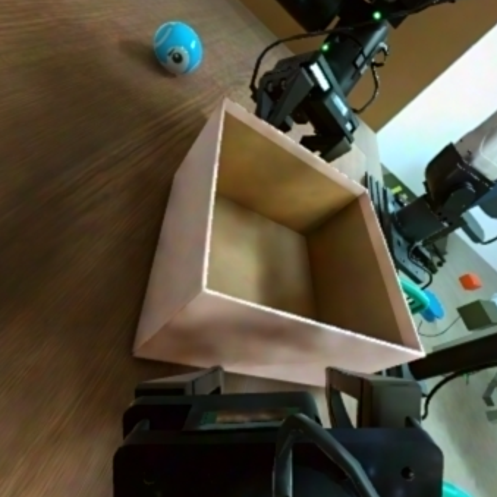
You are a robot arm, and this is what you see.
Edge to edge, the blue ball spans 6 centimetres.
As the crow flies, the blue ball @ (173, 44) to the pale pink box @ (282, 217) is 25 centimetres.
The estimated depth of the blue ball from the camera is 37 centimetres.
